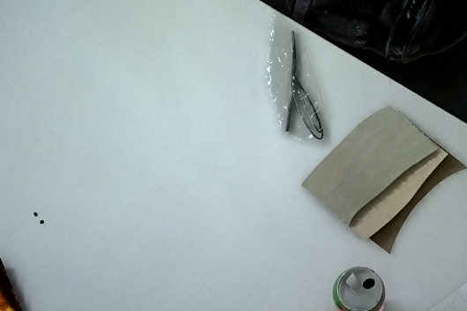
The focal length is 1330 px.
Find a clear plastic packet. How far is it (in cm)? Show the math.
Position in the image: (302, 102)
Edge pixels: (267, 88), (314, 74)
Span in pixels = sqrt((314 - 267)^2 + (88 - 74)^2) = 49 px
Actual span: about 6.9 cm
Depth = focal length * actual span / span in pixels = 1330 * 6.9 / 49 = 187.3 cm
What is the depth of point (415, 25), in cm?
193.0
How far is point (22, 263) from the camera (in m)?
1.739
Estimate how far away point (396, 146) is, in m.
1.806
